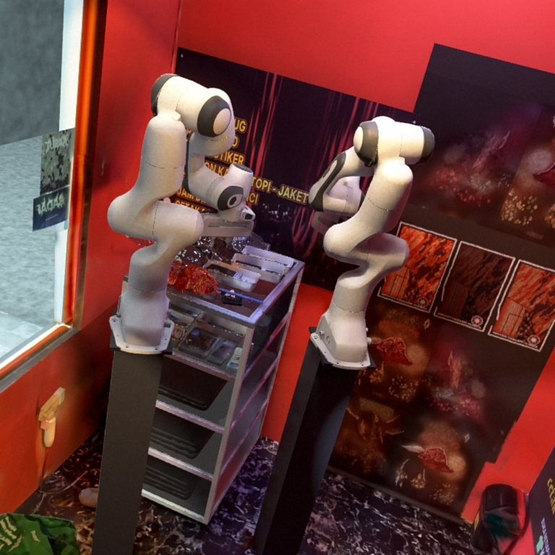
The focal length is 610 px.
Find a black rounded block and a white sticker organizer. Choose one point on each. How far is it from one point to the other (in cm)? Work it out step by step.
Black rounded block: pixel (491, 517), depth ≈ 250.0 cm
White sticker organizer: pixel (263, 264), depth ≈ 229.1 cm
Gap across the image ≈ 138.9 cm
Depth gap = 250.0 - 229.1 = 20.9 cm
Total distance = √(gap across the image² + depth gap²) = √(138.9² + 20.9²) = 140.5 cm
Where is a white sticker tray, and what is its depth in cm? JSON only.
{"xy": [290, 262], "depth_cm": 236.3}
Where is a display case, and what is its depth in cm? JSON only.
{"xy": [257, 347], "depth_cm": 214.1}
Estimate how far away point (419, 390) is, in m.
2.58
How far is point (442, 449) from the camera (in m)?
2.65
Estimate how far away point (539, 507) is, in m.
2.42
